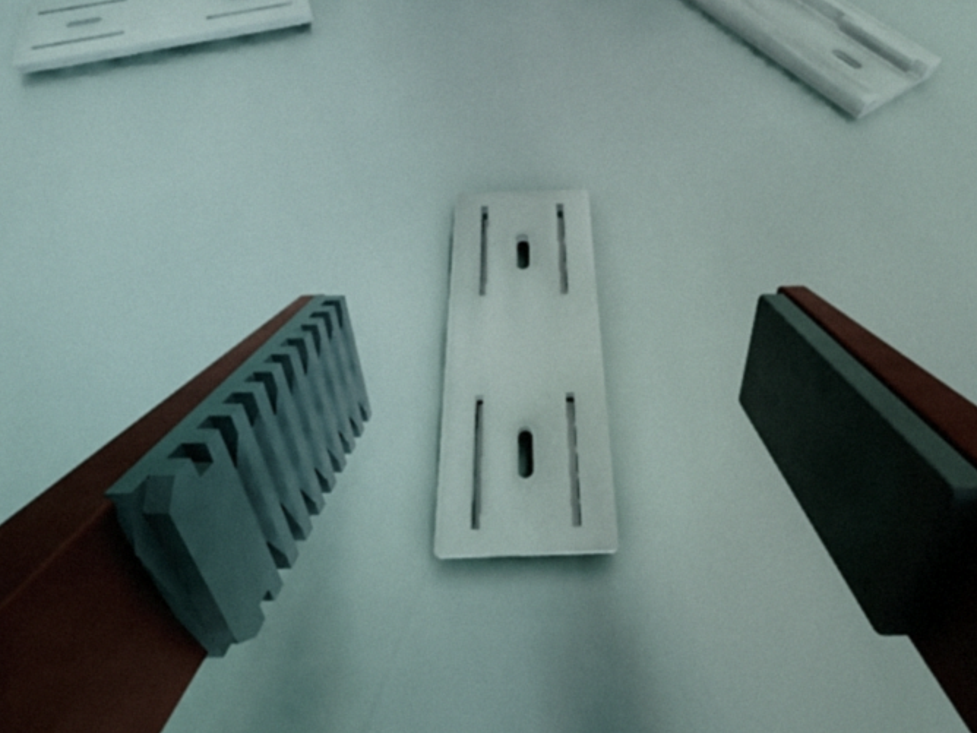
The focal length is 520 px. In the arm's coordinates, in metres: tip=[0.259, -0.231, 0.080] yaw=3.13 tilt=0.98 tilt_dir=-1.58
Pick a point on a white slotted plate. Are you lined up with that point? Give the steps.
White slotted plate: pixel (546, 343)
Where the gripper would land if lowered vertically: (553, 455)
Error right in the picture ≈ -0.001 m
Error up in the picture ≈ 0.031 m
Picture right, in the arm's axes = (cos(yaw), sin(yaw)) = (cos(3.13), sin(3.13)) = (-1.000, 0.012)
Picture up, in the arm's axes = (-sin(yaw), cos(yaw)) = (-0.012, -1.000)
Move = error right × picture right + error up × picture up = -0.001 × (-1.000, 0.012) + 0.031 × (-0.012, -1.000) = (0.001, -0.031) m
New position = tip + move = (0.259, -0.231) + (0.001, -0.031) = (0.260, -0.262) m
Length of the move = √(0.001² + (-0.031)²) = 0.031 m
Lined up (within 0.02 m)? 0.031 ≥ 0.02, so no
